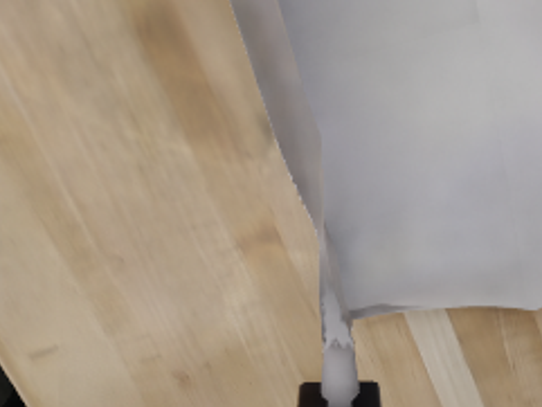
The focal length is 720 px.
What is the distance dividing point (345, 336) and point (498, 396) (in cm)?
33.9

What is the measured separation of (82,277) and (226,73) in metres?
0.160

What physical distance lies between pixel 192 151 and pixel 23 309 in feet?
0.498

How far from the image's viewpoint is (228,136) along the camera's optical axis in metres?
0.431

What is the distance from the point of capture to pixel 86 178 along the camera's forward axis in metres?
0.444

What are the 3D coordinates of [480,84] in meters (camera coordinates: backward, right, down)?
(-0.405, 0.121, -0.069)

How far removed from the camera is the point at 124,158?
439mm

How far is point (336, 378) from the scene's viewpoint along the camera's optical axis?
0.179m

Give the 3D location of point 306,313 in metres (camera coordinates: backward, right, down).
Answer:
(-0.468, 0.024, 0.071)

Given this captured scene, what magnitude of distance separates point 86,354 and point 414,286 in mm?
217

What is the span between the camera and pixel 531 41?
0.398 metres

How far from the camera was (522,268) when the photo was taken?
446mm

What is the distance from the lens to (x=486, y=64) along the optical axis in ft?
1.319

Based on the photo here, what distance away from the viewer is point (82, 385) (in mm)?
492
